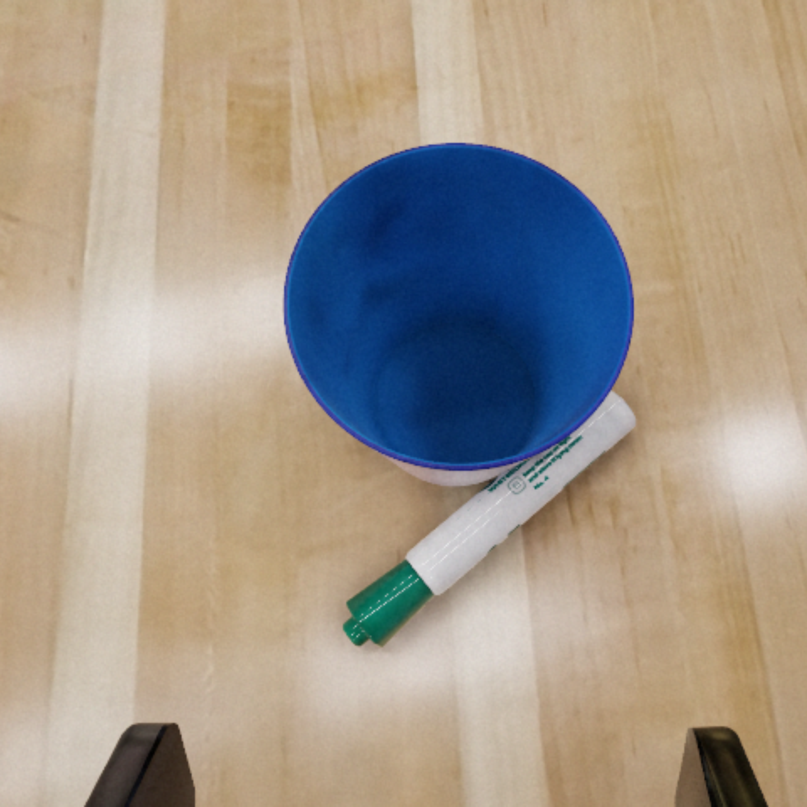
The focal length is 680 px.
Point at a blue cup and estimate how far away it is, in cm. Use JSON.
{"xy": [508, 308], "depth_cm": 23.2}
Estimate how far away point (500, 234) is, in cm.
19.8
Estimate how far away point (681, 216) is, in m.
0.275
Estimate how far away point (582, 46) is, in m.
0.294
